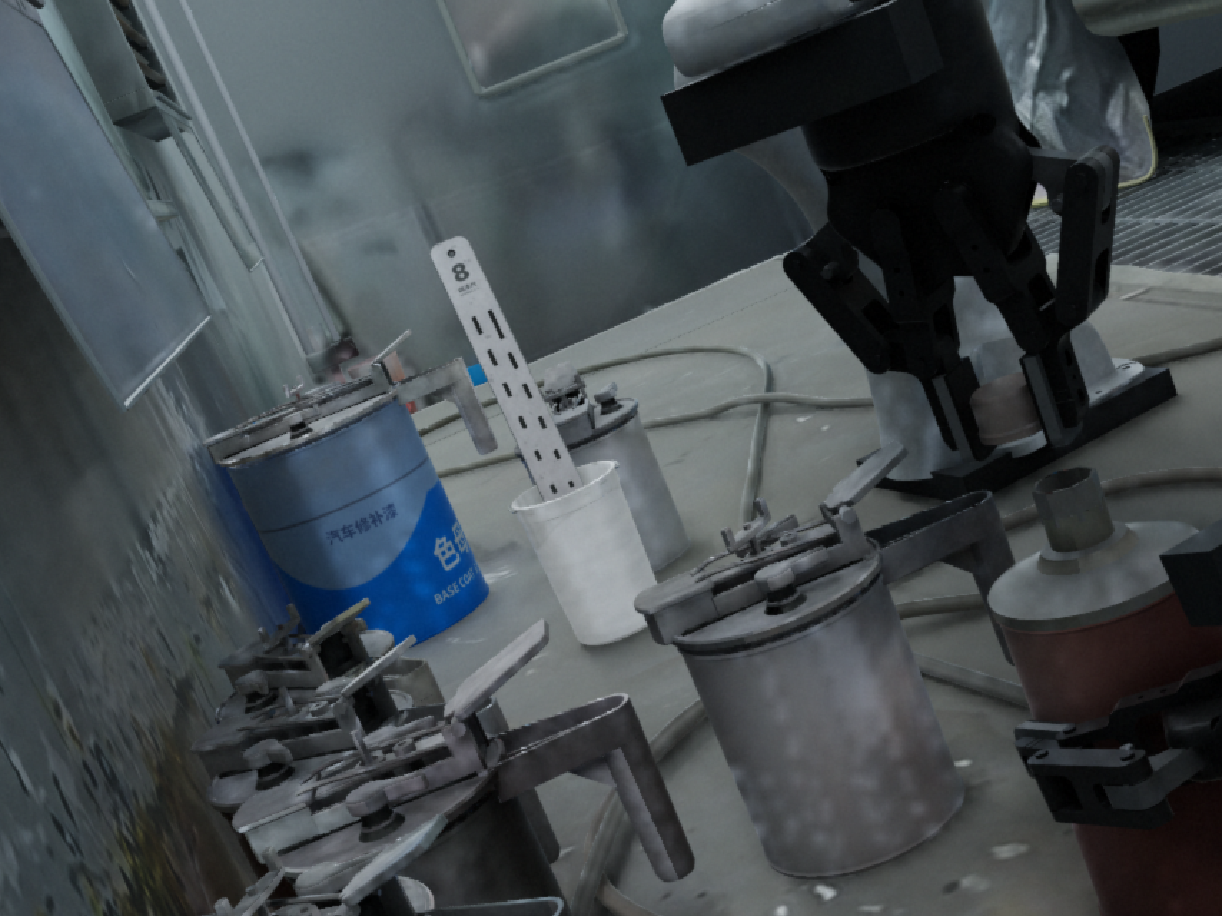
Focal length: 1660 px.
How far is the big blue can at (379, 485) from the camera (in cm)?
149.5
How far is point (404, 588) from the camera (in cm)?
147.3
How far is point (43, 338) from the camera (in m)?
1.070
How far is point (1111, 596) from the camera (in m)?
0.607
